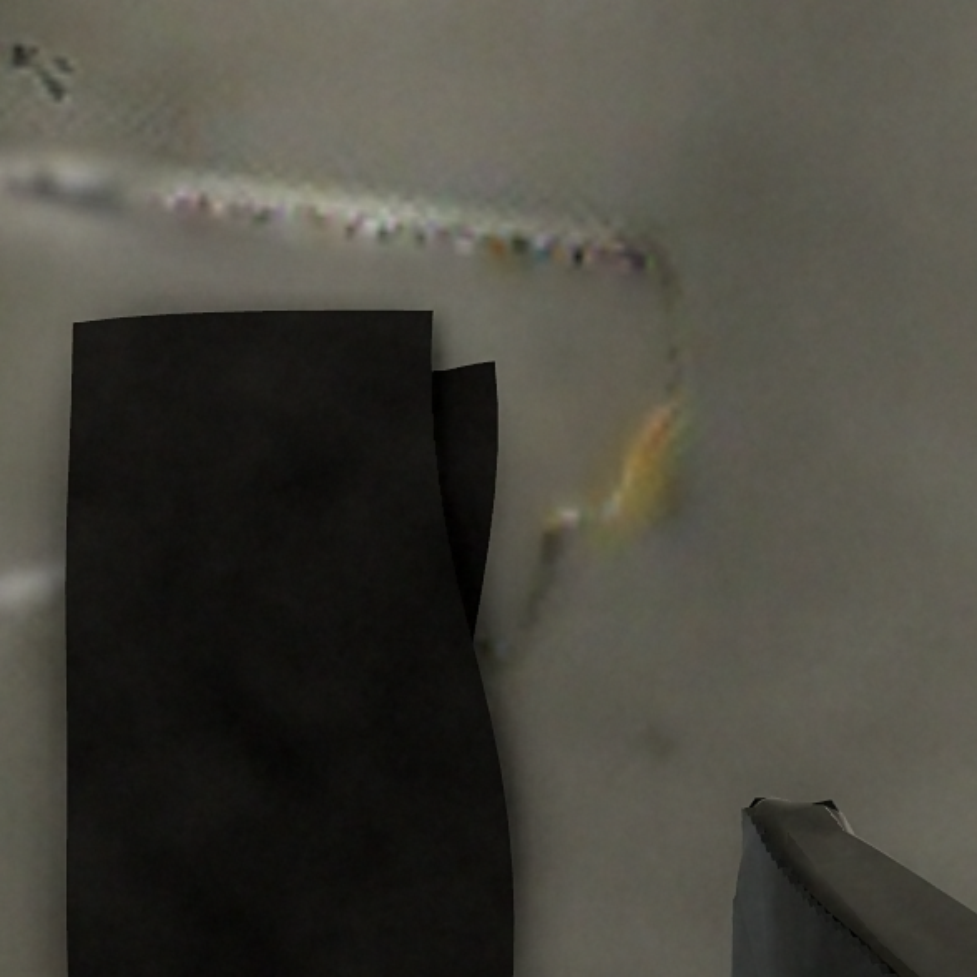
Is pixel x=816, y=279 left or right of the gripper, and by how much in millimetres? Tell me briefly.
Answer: 46 mm right.
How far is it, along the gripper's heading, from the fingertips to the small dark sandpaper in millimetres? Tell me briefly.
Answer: 47 mm forward.
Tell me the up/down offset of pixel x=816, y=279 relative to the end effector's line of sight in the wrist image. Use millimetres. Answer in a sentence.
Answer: I'd say 9 mm up.
